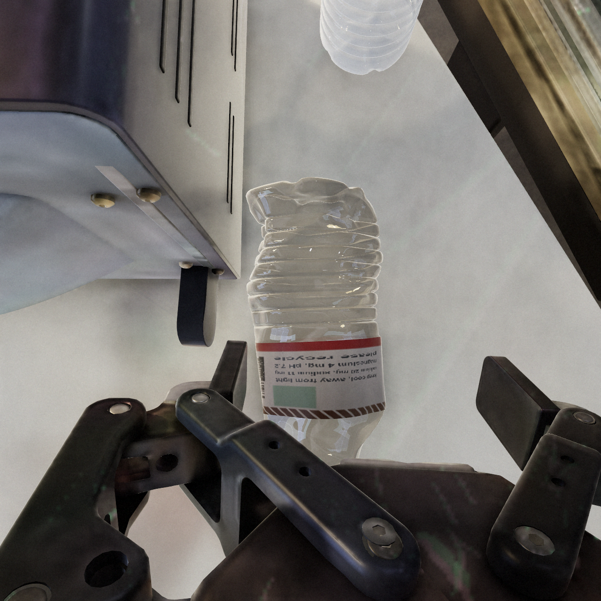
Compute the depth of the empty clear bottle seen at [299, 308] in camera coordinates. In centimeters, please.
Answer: Around 22.5 centimeters
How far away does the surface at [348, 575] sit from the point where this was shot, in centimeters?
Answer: Around 6.5 centimeters
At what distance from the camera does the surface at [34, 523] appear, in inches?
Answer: Around 2.8 inches
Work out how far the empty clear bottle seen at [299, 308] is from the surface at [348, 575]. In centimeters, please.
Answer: Around 16.5 centimeters
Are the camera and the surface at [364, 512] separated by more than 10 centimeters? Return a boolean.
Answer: False
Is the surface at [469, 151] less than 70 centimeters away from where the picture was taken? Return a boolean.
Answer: True
